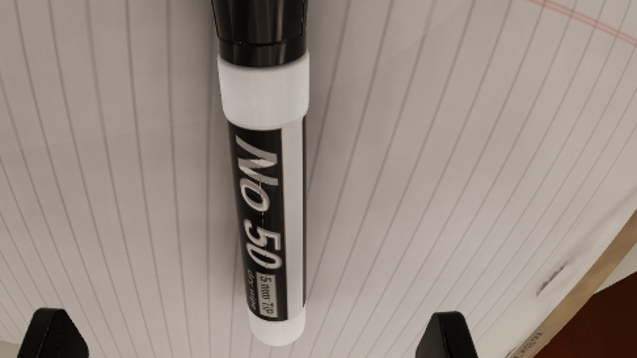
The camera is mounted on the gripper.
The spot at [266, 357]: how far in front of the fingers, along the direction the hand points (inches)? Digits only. 1.1
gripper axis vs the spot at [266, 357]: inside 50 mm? nope
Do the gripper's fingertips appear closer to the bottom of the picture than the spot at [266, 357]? nope
